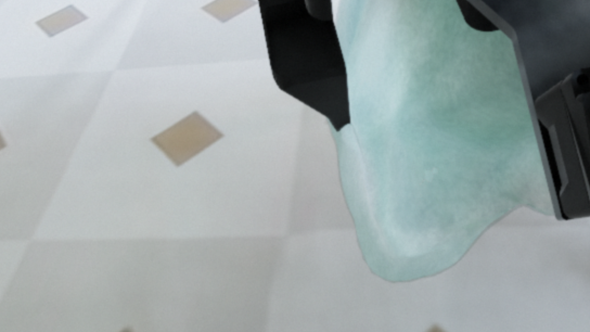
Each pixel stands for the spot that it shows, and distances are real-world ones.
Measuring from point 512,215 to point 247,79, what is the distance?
231mm

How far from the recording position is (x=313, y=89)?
0.179 meters

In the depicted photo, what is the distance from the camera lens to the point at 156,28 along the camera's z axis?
1.851ft

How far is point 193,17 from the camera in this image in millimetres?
570

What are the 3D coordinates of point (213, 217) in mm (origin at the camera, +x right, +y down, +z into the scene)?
(-51, 32, 380)

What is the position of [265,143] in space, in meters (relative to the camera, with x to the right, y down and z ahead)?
(-0.021, -0.015, 0.425)

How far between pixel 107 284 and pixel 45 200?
98mm

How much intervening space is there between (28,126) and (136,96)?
8.7cm

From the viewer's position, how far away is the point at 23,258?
0.375m

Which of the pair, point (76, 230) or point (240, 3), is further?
point (240, 3)

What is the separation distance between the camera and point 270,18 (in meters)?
0.179

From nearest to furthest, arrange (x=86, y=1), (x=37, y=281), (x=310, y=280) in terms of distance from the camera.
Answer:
(x=310, y=280)
(x=37, y=281)
(x=86, y=1)

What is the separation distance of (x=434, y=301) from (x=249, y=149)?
17.0 centimetres

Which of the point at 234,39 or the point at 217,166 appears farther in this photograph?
the point at 234,39

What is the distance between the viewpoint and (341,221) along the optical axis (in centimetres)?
36.4

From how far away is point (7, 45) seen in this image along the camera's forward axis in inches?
22.83

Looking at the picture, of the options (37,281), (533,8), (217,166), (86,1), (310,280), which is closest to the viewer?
(533,8)

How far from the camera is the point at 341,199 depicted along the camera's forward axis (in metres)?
0.377

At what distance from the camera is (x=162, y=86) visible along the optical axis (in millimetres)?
494

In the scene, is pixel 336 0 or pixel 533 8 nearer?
pixel 533 8

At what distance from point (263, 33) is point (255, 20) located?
2.5cm

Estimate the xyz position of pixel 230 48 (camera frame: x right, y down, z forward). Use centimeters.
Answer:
(-5.5, -10.0, 52.2)

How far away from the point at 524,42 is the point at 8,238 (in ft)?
1.182
